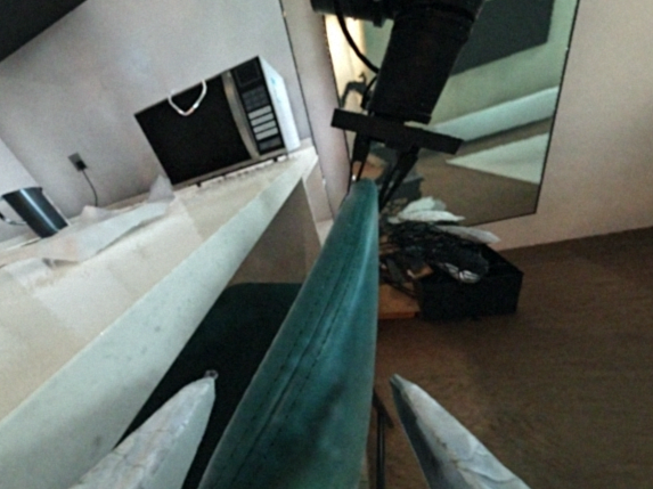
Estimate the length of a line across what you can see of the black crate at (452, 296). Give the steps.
Physical span ~ 47.7 cm
Edges: (451, 214), (451, 319)
Span in pixels = 319 - 214 = 105 px
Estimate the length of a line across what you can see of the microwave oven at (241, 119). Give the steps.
Physical span ~ 54.9 cm
Edges: (158, 159), (288, 98)
Span in pixels = sqrt((288 - 158)**2 + (159 - 98)**2) = 144 px
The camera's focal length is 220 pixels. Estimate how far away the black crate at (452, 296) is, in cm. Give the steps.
Depth = focal length * physical span / span in pixels = 220 * 47.7 / 105 = 99.9 cm
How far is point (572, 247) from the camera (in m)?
1.13
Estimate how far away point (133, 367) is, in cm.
10.2
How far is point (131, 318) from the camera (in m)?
0.11
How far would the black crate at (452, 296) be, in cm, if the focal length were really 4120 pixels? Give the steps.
Depth = focal length * physical span / span in pixels = 4120 * 47.7 / 105 = 1871.7 cm
